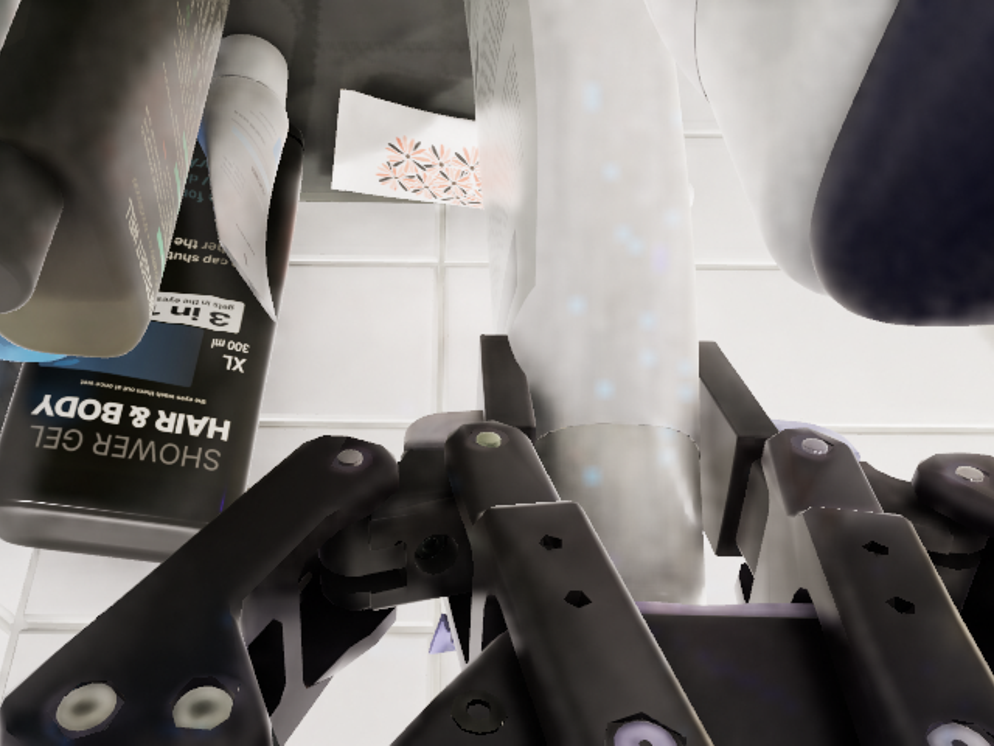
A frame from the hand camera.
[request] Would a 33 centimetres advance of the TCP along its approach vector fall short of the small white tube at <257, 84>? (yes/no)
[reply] no
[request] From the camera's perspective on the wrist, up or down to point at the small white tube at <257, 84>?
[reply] up
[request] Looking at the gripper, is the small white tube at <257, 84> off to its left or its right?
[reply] left
